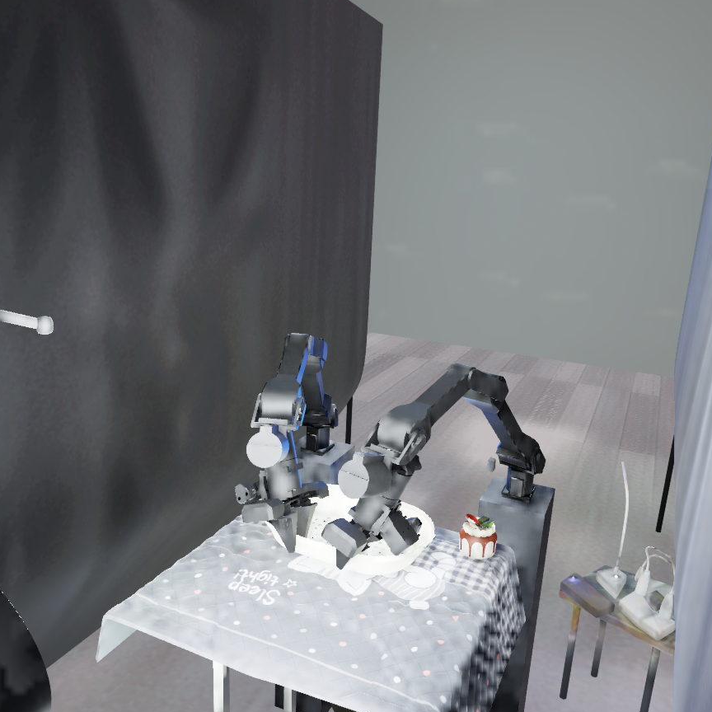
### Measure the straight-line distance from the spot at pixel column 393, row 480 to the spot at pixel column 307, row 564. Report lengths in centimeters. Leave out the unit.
25.3

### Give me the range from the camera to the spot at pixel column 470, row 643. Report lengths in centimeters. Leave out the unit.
99.8

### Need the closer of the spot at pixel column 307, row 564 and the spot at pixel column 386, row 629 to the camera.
spot at pixel column 386, row 629

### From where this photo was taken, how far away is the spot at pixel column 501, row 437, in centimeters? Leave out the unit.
138.3

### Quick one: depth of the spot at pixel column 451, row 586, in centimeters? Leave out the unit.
112.6

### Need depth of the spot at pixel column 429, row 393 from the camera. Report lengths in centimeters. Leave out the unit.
112.9

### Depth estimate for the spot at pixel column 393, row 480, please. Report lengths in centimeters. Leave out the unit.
105.2

